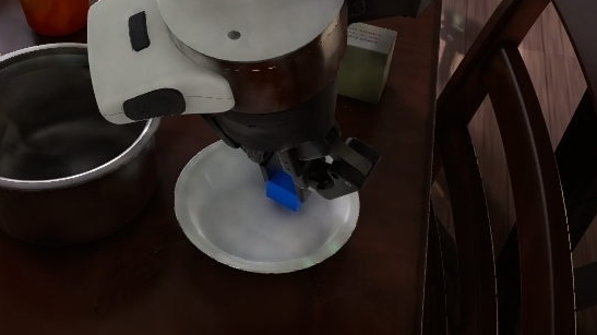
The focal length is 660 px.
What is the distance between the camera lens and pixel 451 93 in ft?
2.167

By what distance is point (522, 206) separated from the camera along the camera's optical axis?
0.505 meters

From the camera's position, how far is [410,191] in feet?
1.798

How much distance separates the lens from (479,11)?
2125 mm

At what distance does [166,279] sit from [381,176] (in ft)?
0.655

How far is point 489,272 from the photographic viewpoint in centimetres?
54.5

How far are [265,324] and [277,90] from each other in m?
0.200

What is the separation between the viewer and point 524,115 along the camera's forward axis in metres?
0.544

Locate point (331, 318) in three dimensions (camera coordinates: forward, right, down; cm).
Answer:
(45.8, 2.2, 10.6)

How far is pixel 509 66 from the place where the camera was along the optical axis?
587mm

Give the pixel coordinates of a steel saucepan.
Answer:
[83, 177]

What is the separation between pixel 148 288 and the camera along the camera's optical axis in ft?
1.520

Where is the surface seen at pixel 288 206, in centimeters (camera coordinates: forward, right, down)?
(51.2, -0.8, 3.1)

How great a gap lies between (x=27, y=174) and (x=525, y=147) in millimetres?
394

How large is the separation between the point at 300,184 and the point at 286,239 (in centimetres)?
5.6
